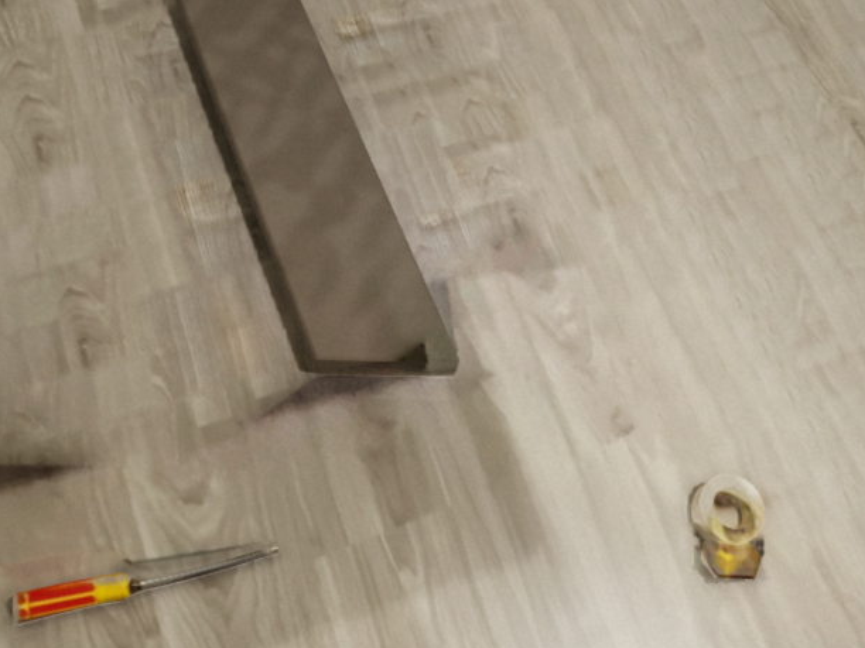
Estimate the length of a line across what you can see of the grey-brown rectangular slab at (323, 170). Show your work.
True size ≈ 14.7 cm
Endpoints: (251, 202), (367, 151)
Size in the image = √((367 − 251)² + (202 − 151)²) = 127 px
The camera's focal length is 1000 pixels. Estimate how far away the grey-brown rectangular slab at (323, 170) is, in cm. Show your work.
Depth = focal length × true size ÷ size in the image = 1000 × 14.7 ÷ 127 = 115.7 cm
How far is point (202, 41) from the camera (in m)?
1.24
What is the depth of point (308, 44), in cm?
126.8
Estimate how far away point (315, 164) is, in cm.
118.2
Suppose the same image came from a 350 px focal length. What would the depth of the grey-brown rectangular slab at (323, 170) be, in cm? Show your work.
Depth = focal length × true size ÷ size in the image = 350 × 14.7 ÷ 127 = 40.5 cm
